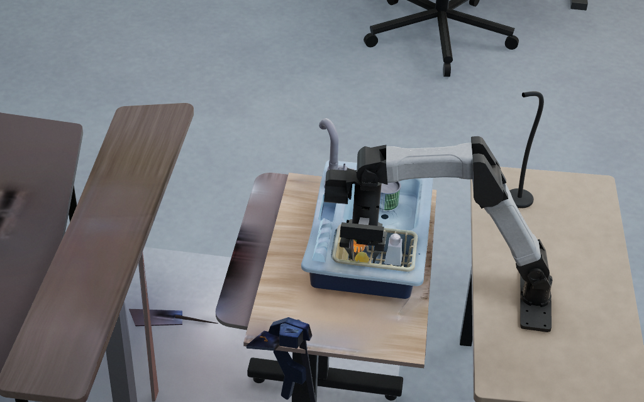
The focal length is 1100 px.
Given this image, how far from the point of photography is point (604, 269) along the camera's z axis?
2.634 metres

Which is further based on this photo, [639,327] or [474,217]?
[474,217]

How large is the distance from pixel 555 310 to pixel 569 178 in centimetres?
49.9

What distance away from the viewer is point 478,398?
2326 millimetres

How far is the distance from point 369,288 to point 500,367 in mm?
337

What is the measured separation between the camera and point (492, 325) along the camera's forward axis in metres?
2.482

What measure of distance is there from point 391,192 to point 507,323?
417 millimetres

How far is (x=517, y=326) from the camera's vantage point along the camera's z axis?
8.140 feet

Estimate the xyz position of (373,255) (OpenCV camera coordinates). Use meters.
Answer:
(0.114, 0.120, 2.416)

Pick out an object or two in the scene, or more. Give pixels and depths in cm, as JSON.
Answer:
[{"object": "salt shaker", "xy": [392, 257], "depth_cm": 248.8}, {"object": "faucet spout", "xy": [333, 134], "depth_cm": 254.4}, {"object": "blue clamp", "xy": [297, 331], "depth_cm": 229.0}, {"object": "yellow dish rack", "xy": [343, 255], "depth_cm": 244.8}]

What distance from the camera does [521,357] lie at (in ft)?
7.913

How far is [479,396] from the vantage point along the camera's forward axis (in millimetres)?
2323

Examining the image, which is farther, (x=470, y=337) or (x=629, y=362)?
(x=470, y=337)

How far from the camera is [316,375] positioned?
2.697 metres

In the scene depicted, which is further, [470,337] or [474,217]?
[470,337]

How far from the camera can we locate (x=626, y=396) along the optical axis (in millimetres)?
2335

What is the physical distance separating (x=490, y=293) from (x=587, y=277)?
0.814 feet

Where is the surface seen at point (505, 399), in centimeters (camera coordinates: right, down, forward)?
(38.8, 42.2, 232.0)
